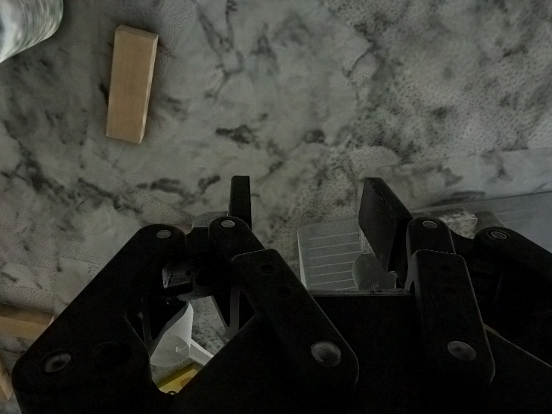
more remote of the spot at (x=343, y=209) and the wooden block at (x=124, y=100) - The spot at (x=343, y=209)
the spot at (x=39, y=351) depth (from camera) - 76 mm
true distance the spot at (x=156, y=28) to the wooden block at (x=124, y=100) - 52 mm
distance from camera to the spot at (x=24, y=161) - 316 mm
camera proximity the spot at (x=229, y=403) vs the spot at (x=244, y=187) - The spot at (x=229, y=403)
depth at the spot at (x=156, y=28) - 274 mm
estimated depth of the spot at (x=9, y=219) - 343 mm
